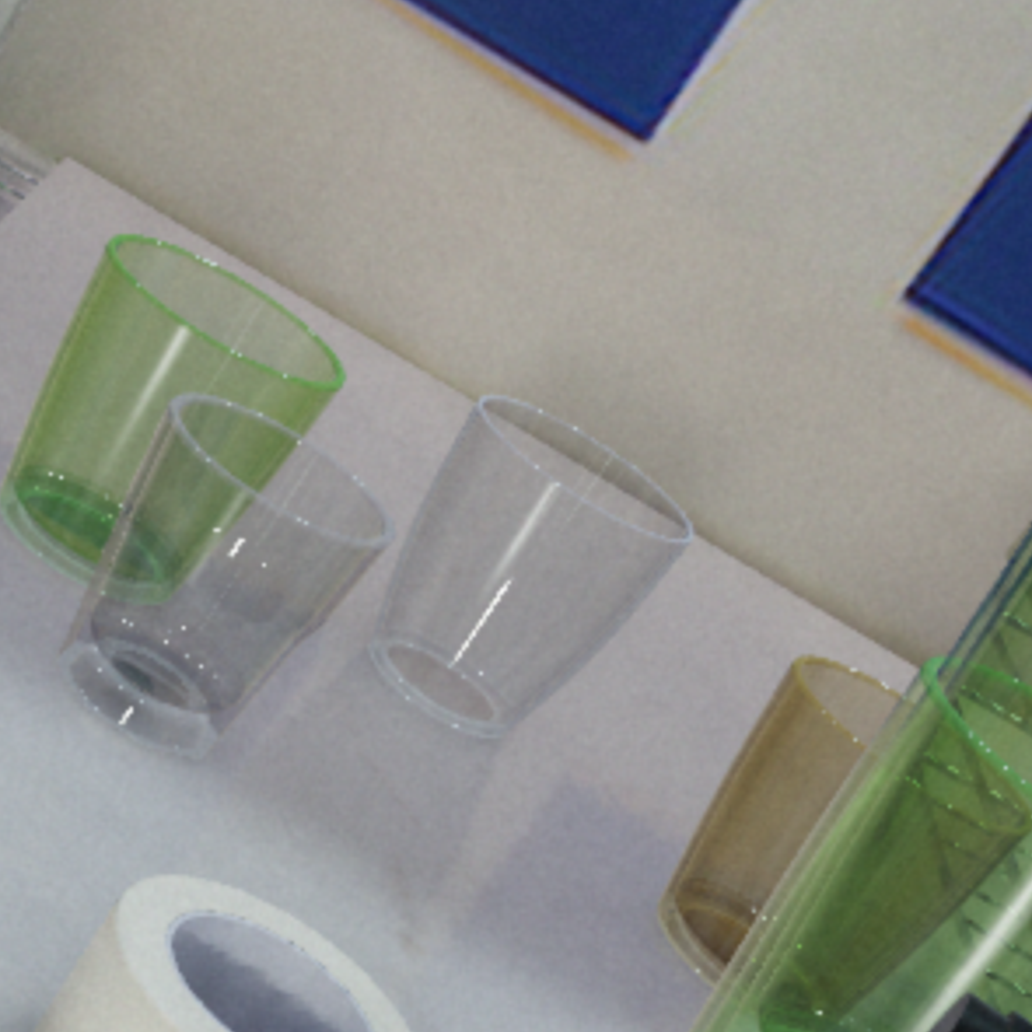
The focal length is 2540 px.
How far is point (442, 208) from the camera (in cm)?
107.7
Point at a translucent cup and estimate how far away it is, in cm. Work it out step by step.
Pixel: (481, 620)
Opposite edges: (417, 513), (608, 641)
Size in the image = sqrt((608 - 417)^2 + (641 - 513)^2) = 230 px
Actual size ≈ 6.6 cm
Distance = focal length * actual size / size in the image = 2540 * 6.6 / 230 = 72.9 cm
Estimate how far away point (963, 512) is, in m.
1.09
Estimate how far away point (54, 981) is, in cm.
50.4
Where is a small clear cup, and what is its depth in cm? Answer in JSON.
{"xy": [211, 540], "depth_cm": 59.3}
